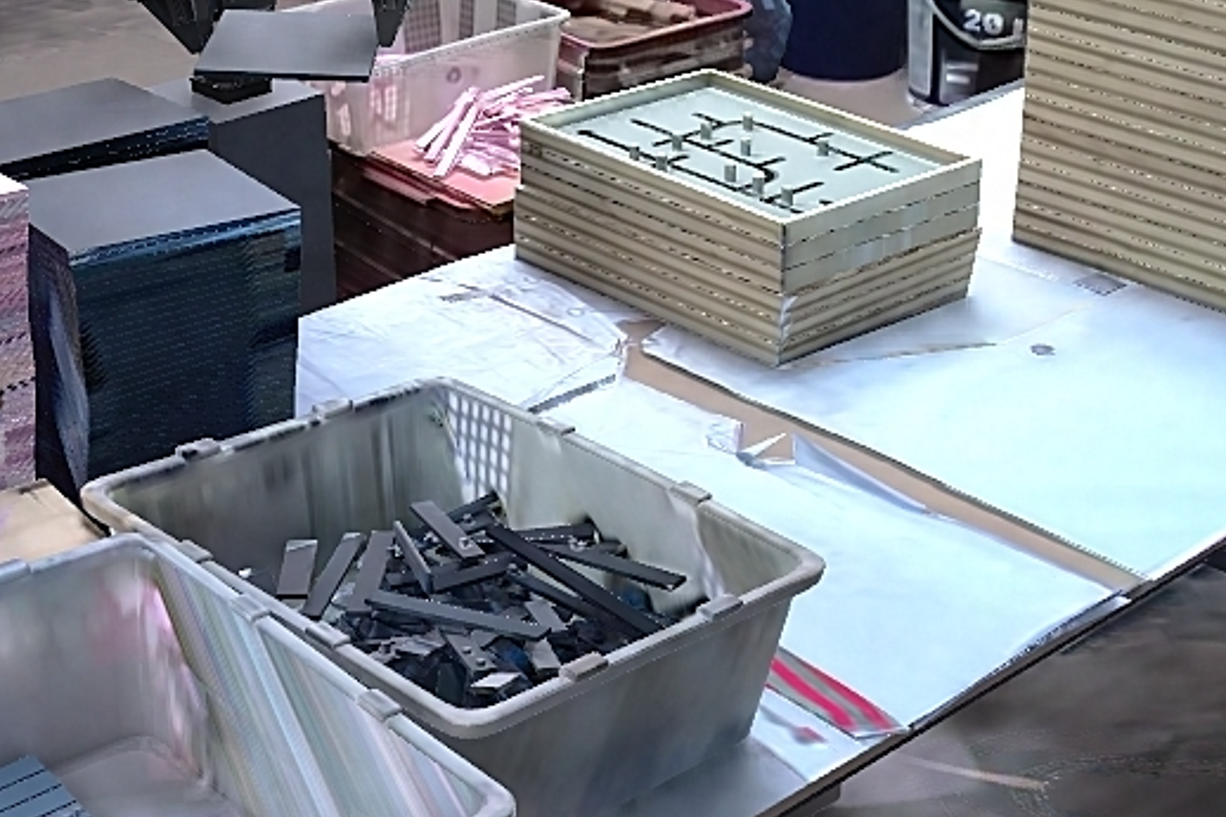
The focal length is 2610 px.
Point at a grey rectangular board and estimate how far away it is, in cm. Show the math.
Pixel: (308, 34)
Edges: (206, 42), (378, 49)
Size in pixels = sqrt((378 - 206)^2 + (49 - 42)^2) = 172 px
Real size: about 15.8 cm
Depth = focal length * real size / size in pixels = 2610 * 15.8 / 172 = 239.8 cm
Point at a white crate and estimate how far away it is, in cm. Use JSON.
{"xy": [65, 676], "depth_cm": 191.4}
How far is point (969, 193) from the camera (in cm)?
275.2
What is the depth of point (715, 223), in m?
2.623
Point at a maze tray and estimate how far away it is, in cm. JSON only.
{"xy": [940, 174], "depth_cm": 270.6}
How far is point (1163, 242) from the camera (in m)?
2.819
